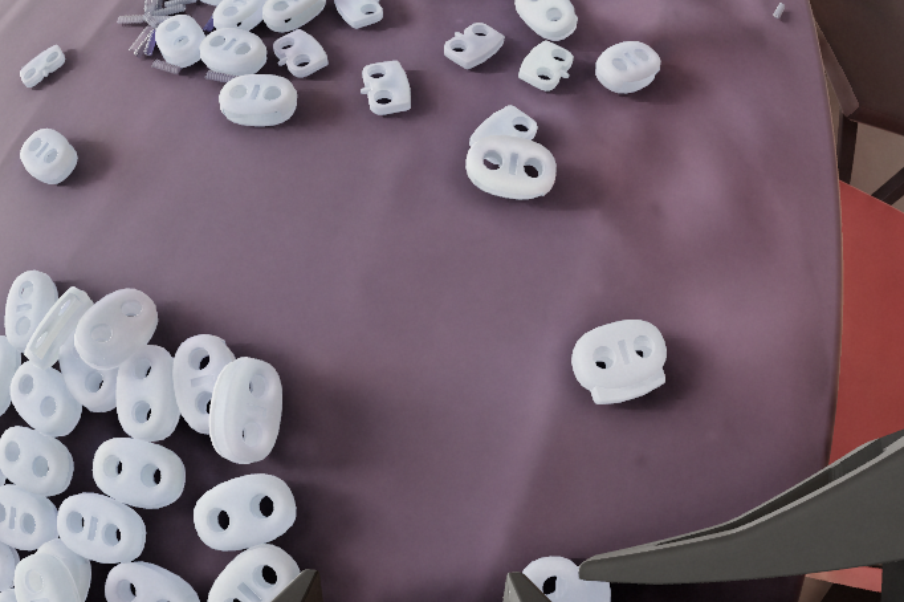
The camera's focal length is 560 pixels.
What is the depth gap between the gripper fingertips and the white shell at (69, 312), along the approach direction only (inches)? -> 1.5 inches
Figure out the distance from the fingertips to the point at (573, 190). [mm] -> 105 millimeters
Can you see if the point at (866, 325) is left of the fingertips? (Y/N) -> N
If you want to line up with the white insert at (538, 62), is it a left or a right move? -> right
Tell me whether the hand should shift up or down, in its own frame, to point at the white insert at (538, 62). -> up
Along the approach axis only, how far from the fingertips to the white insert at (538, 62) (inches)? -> 3.3 inches
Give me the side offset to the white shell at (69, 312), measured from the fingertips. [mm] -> left 89 millimeters
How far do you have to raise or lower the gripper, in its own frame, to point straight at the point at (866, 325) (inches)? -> down 0.9 inches
